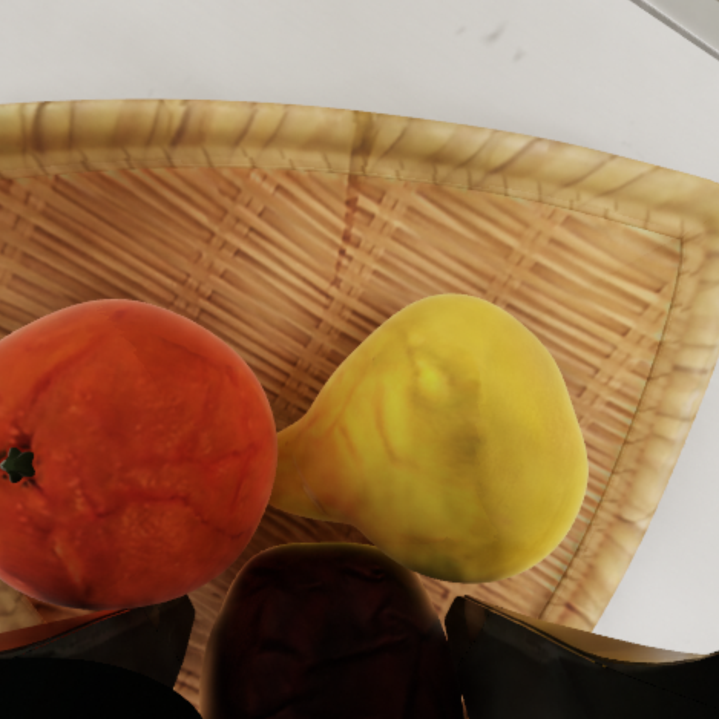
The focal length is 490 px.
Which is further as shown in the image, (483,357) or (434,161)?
(434,161)

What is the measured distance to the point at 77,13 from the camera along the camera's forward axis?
0.19 m

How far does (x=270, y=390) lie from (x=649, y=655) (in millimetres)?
119

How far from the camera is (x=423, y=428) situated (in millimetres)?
89

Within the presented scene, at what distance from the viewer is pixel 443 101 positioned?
192 mm

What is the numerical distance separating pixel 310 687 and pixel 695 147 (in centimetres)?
21.6

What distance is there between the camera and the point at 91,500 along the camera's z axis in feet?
0.24

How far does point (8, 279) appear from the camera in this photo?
118mm

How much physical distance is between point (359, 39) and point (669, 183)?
12.0cm

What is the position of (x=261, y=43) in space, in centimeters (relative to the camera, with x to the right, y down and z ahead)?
(-3.6, -10.9, 19.1)

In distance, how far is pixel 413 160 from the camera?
0.13 m

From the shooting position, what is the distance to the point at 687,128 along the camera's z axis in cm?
19.7

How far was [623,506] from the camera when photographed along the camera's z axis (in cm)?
14.0

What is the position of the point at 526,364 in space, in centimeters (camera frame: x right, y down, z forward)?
(3.2, 0.2, 9.9)

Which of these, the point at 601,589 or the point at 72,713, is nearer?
the point at 72,713

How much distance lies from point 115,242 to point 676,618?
0.711ft
